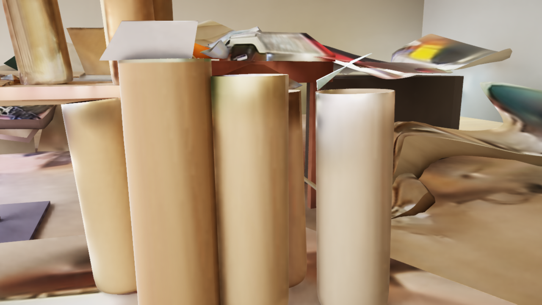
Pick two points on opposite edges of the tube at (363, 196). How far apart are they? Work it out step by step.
Physical size ≈ 11.1 cm
Edge pixels: (316, 196), (391, 196)
Size in the image = 391 - 316 = 75 px
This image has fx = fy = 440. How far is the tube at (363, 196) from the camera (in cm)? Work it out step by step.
Distance from the camera = focal length · physical size / size in the image = 440 · 11.1 / 75 = 65.1 cm
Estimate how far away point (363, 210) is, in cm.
62.1
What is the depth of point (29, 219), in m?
2.239
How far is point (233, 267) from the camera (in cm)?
61.1
